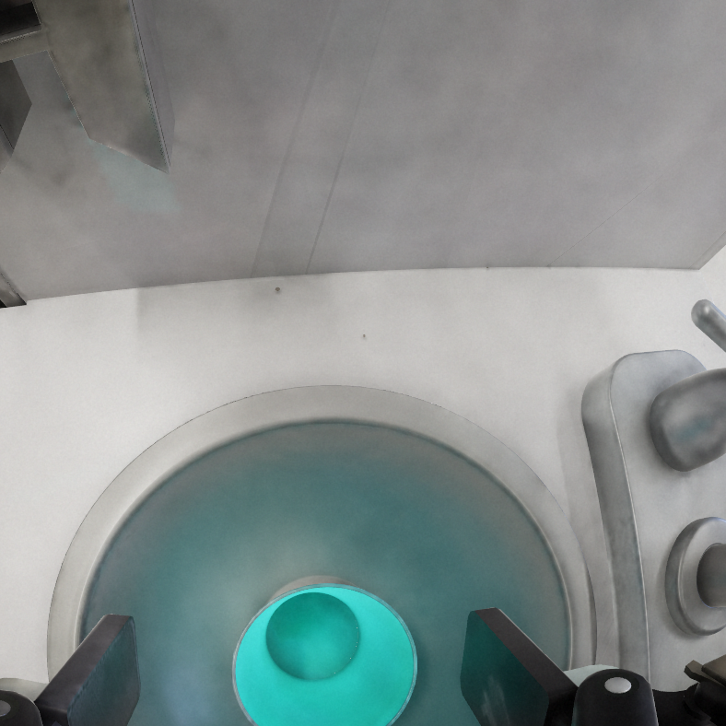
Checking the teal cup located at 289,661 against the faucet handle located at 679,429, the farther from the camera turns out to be the teal cup.
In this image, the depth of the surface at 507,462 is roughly 146 mm.
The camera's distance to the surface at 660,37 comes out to 88 mm.
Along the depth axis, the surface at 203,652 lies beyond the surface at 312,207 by 21 mm.
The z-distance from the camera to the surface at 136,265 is 144 mm.
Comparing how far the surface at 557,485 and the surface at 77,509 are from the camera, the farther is the surface at 557,485.
